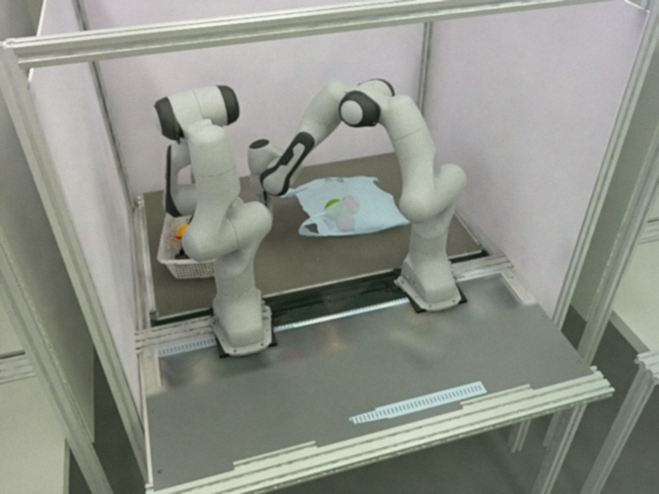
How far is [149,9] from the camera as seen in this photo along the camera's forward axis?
2.039 m

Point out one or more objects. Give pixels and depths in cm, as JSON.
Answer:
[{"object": "light blue plastic bag", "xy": [369, 215], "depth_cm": 219.9}]

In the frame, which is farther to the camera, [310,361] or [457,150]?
[457,150]

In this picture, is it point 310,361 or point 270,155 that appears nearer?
point 310,361

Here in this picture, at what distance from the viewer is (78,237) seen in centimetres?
126.6

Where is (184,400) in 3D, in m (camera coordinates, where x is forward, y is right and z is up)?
(1.672, -0.391, -0.414)

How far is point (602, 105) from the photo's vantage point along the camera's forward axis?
152.5cm

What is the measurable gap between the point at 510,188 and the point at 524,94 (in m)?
0.316

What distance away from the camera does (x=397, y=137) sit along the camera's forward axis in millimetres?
1739

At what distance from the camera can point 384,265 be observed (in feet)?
6.892

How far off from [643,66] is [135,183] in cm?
178.3

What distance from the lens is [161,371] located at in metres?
1.750

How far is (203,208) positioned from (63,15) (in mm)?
655

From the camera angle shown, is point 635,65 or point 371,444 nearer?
point 635,65

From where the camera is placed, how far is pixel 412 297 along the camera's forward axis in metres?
1.952

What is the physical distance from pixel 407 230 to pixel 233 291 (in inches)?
30.00

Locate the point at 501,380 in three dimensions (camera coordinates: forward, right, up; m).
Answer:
(1.718, 0.476, -0.369)

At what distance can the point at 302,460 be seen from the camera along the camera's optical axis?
1.533 meters
